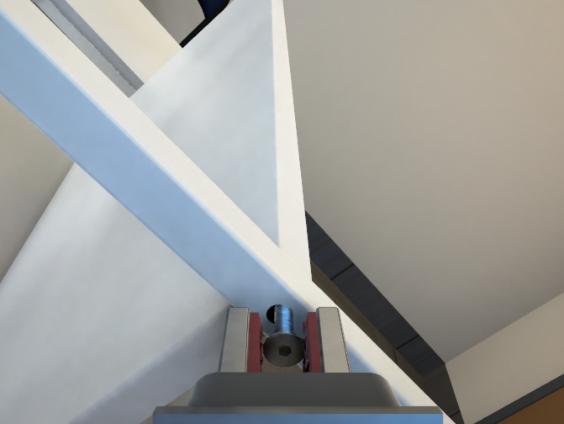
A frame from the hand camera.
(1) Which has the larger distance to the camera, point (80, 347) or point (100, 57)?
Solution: Point (100, 57)
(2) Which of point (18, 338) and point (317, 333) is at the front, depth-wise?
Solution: Point (317, 333)
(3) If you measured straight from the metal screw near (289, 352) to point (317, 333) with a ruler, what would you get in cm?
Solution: Approx. 1.3 cm
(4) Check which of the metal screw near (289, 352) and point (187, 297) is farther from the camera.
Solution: Point (187, 297)
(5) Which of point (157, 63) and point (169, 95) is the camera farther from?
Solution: Point (157, 63)
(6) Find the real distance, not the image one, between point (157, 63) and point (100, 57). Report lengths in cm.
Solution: Approx. 11.5 cm
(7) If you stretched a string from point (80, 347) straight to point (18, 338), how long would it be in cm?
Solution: Approx. 8.7 cm
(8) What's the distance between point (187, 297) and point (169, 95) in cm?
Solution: Approx. 32.6 cm
